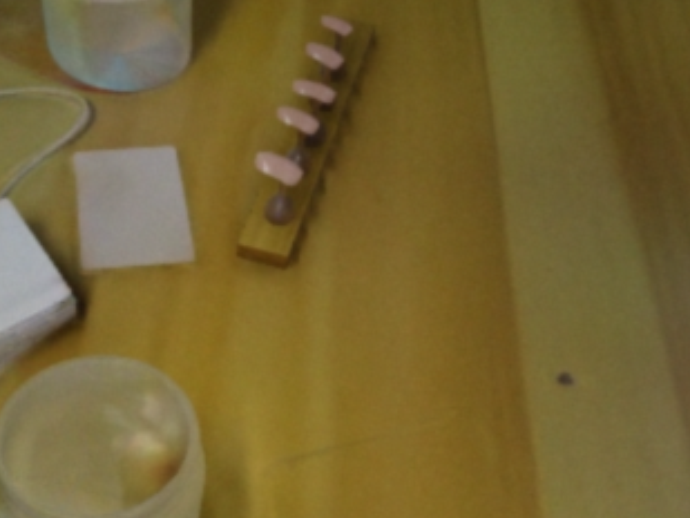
The z-distance from the camera to the nail tip stand located at 284,210 is 30.3 cm.
The frosted jar located at 81,467 sits 21.4 cm from the camera.
The spot at pixel 5,206 has a depth from the camera of 27.6 cm.
